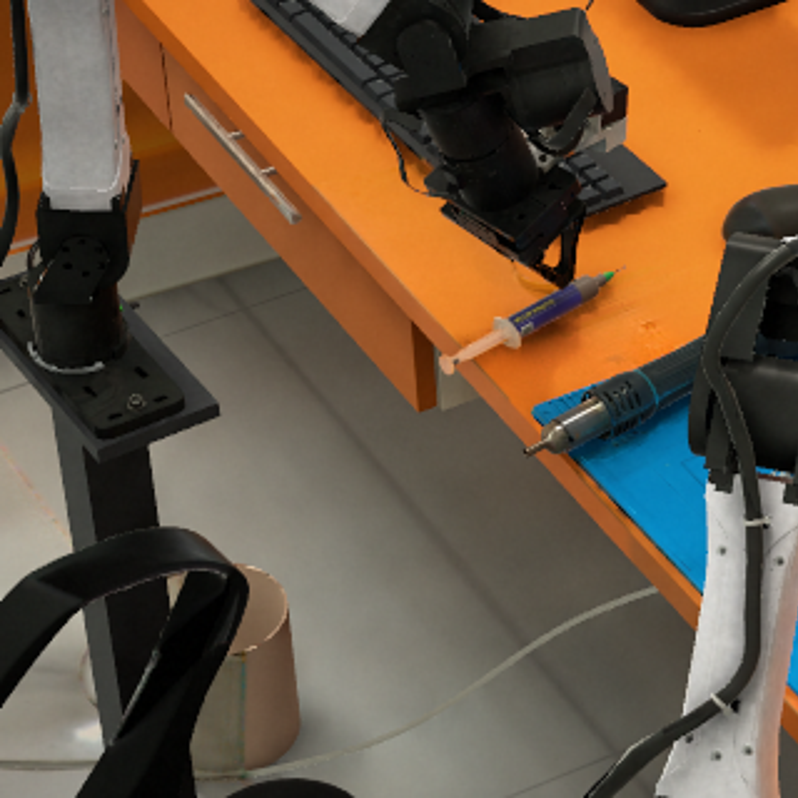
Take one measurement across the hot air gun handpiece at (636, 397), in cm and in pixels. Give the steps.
Real size ≈ 3.6 cm
Edge pixels: (623, 372), (647, 418)
Apparent size = √((647 − 623)² + (418 − 372)²) = 52 px
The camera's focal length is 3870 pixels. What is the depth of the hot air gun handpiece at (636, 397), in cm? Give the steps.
Distance from the camera = focal length × real size / apparent size = 3870 × 3.6 / 52 = 267.9 cm
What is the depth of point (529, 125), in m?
2.598
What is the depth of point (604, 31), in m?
3.102
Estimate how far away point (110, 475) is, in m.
2.806
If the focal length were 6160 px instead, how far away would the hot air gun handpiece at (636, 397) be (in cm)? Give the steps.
Distance from the camera = focal length × real size / apparent size = 6160 × 3.6 / 52 = 426.5 cm
